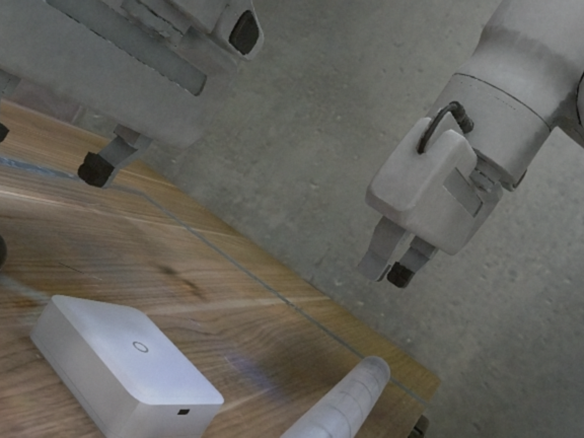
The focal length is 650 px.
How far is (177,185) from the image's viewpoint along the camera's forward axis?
1166 mm

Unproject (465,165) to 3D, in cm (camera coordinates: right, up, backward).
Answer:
(12.4, 3.8, -46.2)

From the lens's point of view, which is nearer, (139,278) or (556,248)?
(139,278)

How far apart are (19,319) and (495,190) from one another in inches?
14.61

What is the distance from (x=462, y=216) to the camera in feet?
1.760

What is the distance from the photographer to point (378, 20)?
1084 millimetres

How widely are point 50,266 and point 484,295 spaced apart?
2.279 feet

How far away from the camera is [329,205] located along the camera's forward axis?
1.076 m

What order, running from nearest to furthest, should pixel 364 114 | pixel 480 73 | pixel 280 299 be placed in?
pixel 480 73 < pixel 280 299 < pixel 364 114

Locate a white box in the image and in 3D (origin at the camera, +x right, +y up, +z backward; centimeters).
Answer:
[105, 378], at (-9.6, -8.2, -33.2)

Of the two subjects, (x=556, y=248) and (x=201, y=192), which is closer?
(x=556, y=248)

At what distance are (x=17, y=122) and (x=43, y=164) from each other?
0.545 feet

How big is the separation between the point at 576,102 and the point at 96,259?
407 mm

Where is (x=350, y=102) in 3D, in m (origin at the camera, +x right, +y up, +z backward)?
(0.098, 0.195, -1.084)

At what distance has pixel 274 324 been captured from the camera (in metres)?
0.707

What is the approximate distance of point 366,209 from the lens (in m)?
1.056

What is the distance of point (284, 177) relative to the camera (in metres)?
1.105

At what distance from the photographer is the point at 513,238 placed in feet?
3.220
